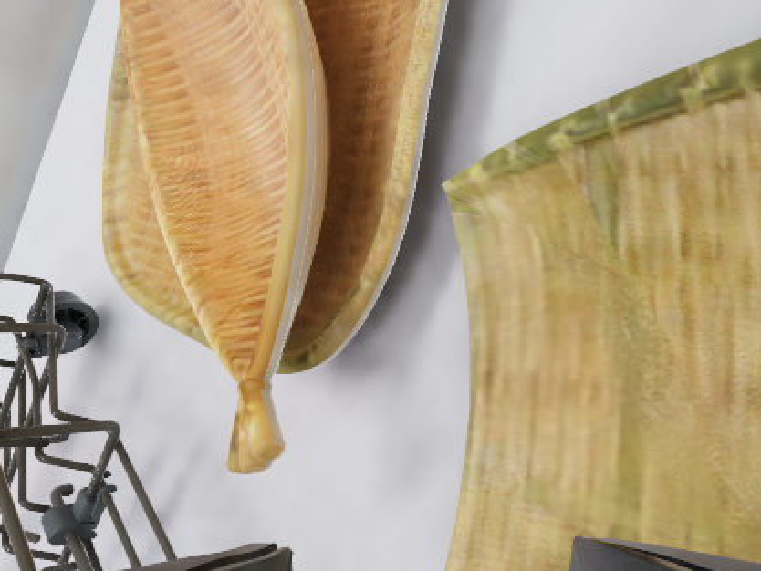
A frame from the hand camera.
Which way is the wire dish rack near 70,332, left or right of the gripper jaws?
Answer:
left
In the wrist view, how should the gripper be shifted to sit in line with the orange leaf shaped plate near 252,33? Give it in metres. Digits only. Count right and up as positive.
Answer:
[-0.060, +0.017]
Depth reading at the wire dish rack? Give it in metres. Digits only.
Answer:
0.406
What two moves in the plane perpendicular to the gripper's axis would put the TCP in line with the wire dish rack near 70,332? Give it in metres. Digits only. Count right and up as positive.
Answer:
[-0.170, -0.136]
